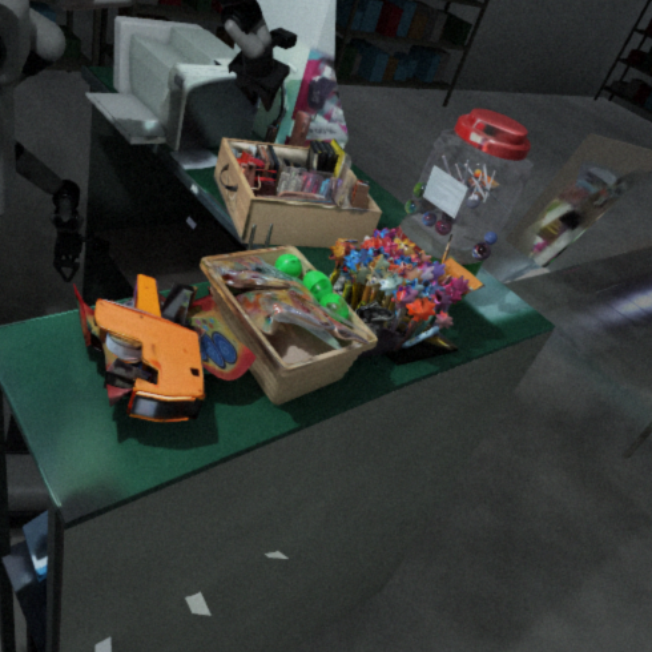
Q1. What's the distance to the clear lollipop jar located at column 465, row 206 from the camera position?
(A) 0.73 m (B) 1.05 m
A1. B

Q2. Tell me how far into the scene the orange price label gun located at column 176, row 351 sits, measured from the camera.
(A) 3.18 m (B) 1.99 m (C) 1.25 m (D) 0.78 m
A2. D

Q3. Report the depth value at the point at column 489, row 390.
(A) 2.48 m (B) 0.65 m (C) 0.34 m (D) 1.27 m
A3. D

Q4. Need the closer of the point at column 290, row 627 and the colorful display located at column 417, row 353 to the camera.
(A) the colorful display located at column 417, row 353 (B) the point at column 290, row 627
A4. A

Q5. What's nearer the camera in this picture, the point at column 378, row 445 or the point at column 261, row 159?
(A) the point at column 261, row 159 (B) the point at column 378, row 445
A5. B

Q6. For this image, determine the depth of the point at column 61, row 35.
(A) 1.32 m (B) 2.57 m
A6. A

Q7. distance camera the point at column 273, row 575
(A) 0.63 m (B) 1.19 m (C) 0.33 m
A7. B

